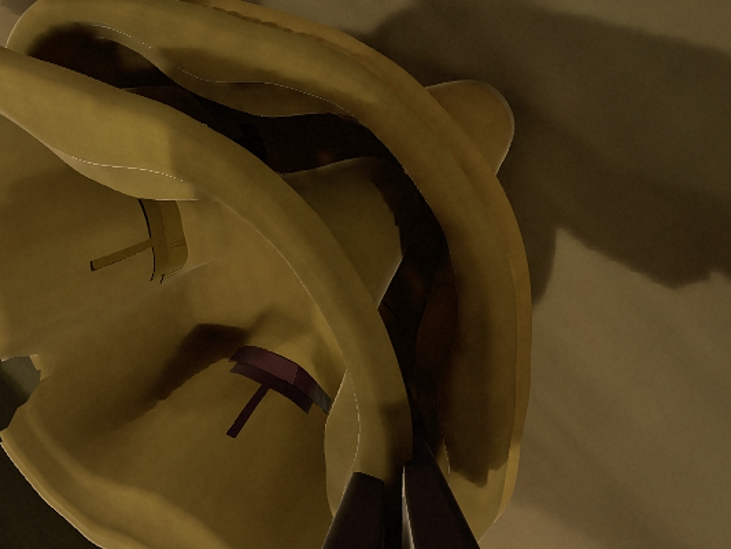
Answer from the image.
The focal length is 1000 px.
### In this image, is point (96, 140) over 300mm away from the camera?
No.

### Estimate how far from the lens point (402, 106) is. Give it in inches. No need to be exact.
I'd estimate 5in.

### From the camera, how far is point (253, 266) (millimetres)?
Estimated at 197mm.

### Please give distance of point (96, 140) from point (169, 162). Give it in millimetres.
I get 12mm.

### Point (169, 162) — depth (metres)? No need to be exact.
Around 0.12m.

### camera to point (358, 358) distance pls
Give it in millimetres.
It's about 120mm away.

